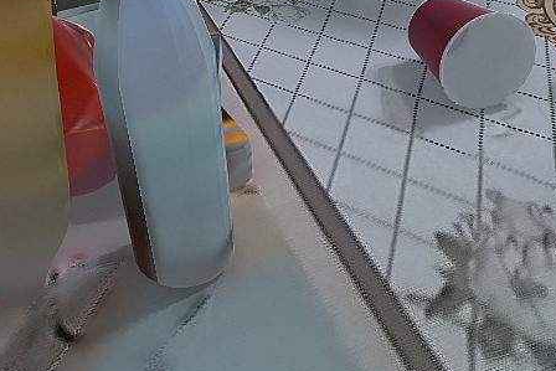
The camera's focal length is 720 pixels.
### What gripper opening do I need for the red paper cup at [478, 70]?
Around 8.5 cm.

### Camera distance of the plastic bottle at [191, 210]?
Around 46.5 cm.

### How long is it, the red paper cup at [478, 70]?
Around 12.0 cm.

